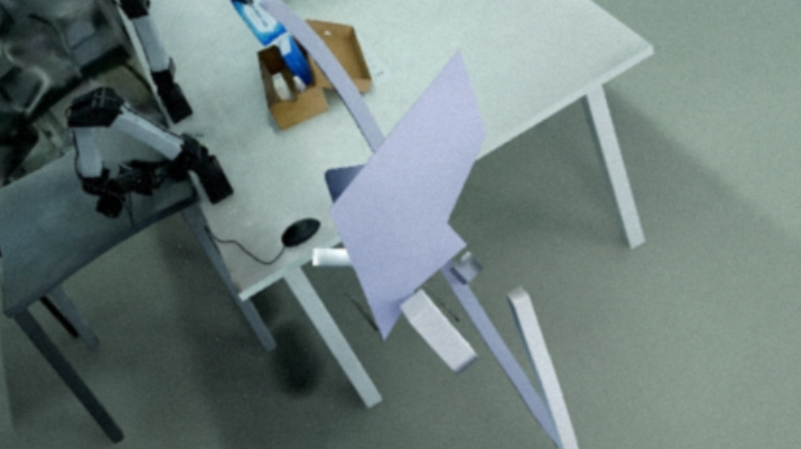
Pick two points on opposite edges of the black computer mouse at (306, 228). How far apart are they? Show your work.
True size ≈ 10.7 cm
Edge pixels: (281, 241), (320, 222)
Apparent size = sqrt((320 - 281)^2 + (241 - 222)^2) = 43 px
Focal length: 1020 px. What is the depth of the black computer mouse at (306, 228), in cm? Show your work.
Distance = focal length * true size / apparent size = 1020 * 10.7 / 43 = 253.8 cm
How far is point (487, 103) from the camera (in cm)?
257.8
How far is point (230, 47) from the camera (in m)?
3.285
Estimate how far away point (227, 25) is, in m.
3.390
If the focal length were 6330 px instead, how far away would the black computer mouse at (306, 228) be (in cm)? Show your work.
Distance = focal length * true size / apparent size = 6330 * 10.7 / 43 = 1575.1 cm
